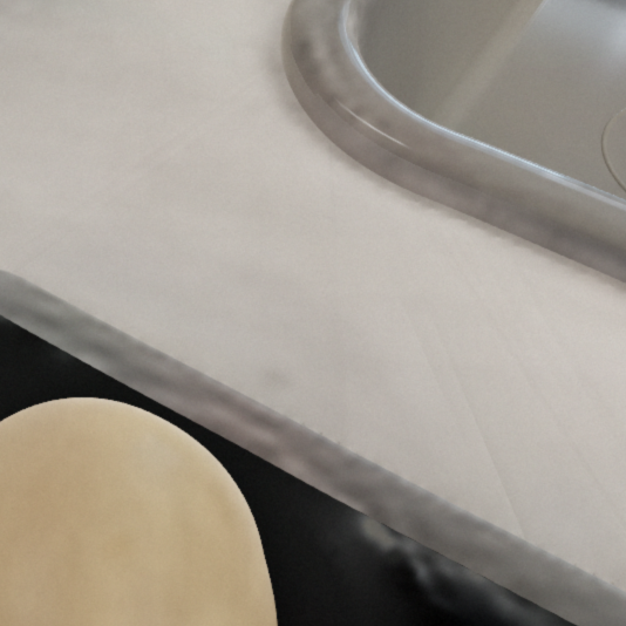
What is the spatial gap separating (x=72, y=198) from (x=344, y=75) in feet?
0.16

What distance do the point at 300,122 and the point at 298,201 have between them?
1.9 cm

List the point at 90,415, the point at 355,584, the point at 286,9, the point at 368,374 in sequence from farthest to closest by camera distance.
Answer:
1. the point at 286,9
2. the point at 368,374
3. the point at 355,584
4. the point at 90,415

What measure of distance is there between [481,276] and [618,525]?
0.04m

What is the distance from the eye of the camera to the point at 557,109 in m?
0.28

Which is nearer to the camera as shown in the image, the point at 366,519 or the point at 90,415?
the point at 90,415

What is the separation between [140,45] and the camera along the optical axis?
6.81 inches

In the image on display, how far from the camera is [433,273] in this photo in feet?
0.48

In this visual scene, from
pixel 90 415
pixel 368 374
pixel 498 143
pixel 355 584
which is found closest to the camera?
pixel 90 415

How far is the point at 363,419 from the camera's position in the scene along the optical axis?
5.04 inches

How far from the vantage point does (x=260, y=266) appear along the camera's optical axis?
14.3cm

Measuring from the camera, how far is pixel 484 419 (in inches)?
5.15

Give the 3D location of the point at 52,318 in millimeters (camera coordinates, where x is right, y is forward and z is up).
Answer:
(-33, 126, -1)

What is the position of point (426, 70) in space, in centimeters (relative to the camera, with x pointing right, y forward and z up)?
(2.7, 24.2, 5.8)

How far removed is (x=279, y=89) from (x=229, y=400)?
0.224 feet

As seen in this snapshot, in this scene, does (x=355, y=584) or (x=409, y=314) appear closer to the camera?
(x=355, y=584)

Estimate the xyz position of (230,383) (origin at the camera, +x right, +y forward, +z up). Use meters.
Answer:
(-0.011, 0.129, -0.009)

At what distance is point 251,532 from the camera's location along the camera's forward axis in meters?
0.09

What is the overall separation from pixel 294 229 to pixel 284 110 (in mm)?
28

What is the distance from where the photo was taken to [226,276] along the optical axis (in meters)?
0.14

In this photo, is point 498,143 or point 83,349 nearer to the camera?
point 83,349

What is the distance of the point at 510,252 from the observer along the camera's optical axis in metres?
0.15

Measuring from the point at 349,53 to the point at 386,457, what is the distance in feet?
0.25
